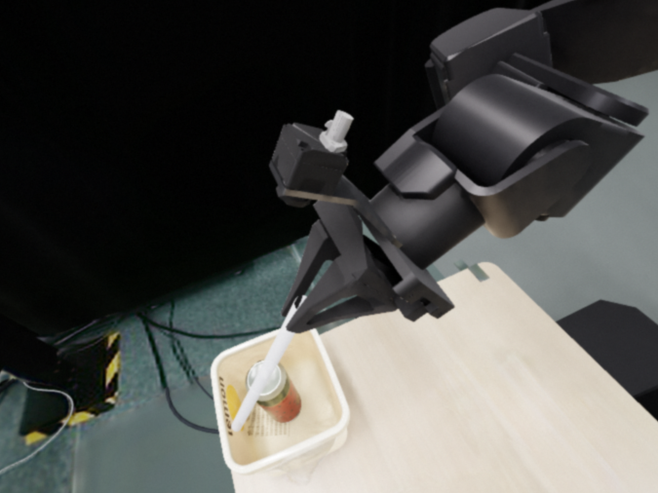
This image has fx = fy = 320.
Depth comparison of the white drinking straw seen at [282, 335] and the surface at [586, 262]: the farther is the surface at [586, 262].
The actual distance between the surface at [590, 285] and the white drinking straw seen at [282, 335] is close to one hundred fifty-one centimetres.
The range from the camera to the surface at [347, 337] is sixty centimetres.
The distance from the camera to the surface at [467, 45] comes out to thirty-one centimetres.
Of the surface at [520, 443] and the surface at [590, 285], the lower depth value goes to the surface at [520, 443].
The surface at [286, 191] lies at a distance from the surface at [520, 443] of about fifty-five centimetres.
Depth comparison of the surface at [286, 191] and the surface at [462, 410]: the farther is the surface at [462, 410].
